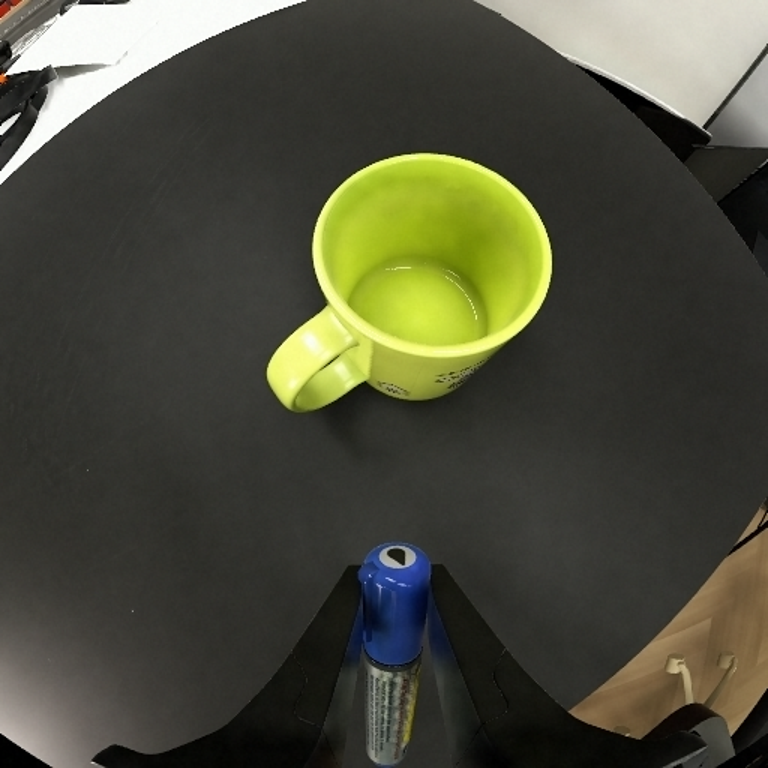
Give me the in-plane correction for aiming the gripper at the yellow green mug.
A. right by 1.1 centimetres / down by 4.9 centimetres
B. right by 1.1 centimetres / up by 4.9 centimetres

B.

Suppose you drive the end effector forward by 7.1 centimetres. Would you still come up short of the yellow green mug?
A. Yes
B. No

A.

